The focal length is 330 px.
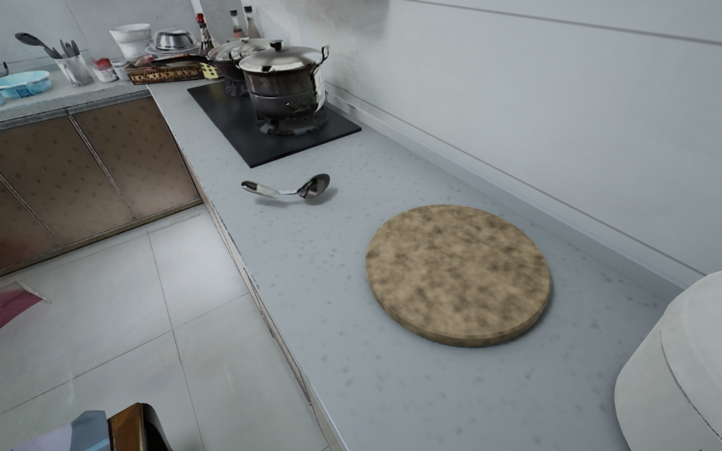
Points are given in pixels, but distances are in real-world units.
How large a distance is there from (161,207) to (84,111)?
640 mm

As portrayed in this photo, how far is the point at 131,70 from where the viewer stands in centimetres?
155.3

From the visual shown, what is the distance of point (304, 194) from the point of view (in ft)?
2.63

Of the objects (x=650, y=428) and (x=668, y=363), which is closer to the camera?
(x=668, y=363)

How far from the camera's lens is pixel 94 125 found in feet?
5.51

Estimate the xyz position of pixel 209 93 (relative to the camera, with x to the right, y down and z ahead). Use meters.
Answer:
(-0.652, -0.570, 1.443)

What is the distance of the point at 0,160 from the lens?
1.55m

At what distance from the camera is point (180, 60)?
1.24m

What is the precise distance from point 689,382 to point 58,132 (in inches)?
89.52

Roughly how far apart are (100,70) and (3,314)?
1287mm

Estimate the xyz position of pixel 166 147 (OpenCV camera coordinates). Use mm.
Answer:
(-1112, -447, 1916)

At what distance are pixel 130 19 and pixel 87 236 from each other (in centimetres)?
120.4

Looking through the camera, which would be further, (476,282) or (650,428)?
(476,282)

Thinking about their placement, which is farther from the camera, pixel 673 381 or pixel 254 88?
pixel 254 88

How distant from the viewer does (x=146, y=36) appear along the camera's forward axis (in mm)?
1586

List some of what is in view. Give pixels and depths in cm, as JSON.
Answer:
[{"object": "cutlery cup", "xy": [76, 67], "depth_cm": 159.5}, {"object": "stockpot", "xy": [274, 80], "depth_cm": 97.1}, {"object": "round board", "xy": [467, 262], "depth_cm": 61.4}, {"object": "metal utensil", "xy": [311, 189], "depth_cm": 80.6}, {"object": "pink dustpan", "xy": [19, 292], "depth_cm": 172.3}]

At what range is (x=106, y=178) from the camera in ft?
6.01

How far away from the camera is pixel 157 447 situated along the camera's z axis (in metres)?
0.96
